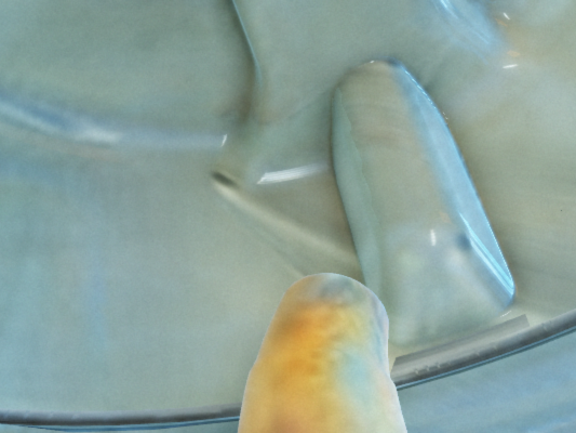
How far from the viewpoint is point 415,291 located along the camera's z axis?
0.410 feet

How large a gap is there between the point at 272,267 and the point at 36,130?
76mm

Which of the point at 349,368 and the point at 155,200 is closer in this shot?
the point at 349,368

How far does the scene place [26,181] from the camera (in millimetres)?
155

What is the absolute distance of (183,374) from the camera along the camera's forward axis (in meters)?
0.134

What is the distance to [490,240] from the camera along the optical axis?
5.24 inches

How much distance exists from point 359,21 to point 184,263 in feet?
0.245

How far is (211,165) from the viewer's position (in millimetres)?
178

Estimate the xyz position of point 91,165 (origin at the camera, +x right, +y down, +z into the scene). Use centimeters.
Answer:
(-5.5, -1.4, 16.8)

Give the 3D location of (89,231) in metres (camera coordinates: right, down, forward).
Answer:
(-0.051, 0.004, 0.153)

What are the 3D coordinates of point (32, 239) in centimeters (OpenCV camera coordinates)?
(-6.2, 0.6, 14.5)

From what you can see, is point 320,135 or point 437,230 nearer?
point 437,230

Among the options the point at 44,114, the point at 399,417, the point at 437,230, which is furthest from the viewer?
the point at 44,114

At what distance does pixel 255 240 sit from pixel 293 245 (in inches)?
0.41

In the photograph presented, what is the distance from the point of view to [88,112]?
16.9cm

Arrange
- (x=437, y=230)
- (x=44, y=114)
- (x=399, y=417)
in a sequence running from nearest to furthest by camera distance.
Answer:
(x=399, y=417), (x=437, y=230), (x=44, y=114)

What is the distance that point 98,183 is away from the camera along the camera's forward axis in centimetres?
16.5

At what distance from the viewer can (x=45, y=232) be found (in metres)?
0.148

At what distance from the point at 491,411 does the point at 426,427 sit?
0.014 m

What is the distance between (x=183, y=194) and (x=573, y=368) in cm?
10.8

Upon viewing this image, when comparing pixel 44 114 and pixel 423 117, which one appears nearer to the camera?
pixel 423 117

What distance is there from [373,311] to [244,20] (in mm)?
80

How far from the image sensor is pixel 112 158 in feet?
0.562
